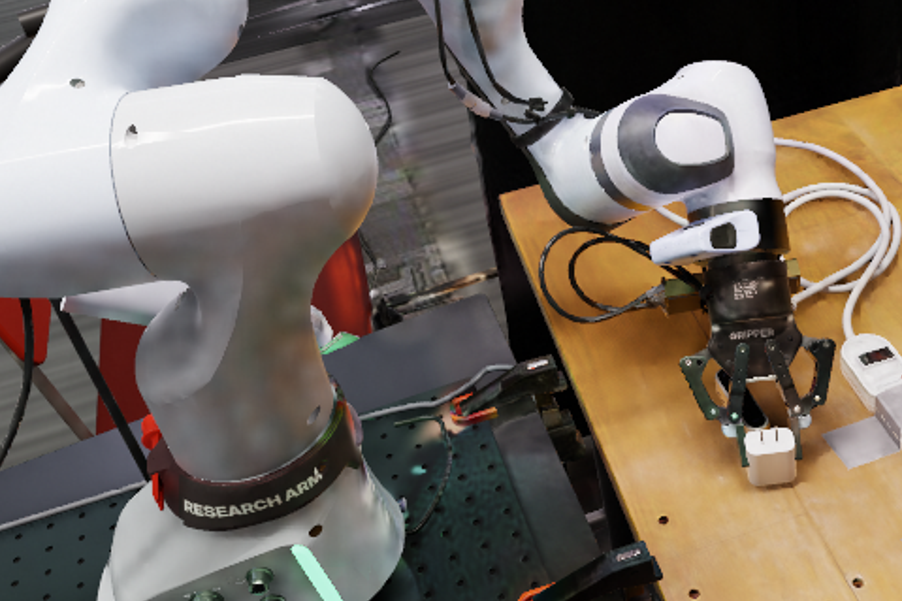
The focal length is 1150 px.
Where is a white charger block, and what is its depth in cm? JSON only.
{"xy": [773, 449], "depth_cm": 98.9}
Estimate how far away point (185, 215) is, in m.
0.62
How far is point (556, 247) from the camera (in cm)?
133.2
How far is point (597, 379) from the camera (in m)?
1.15
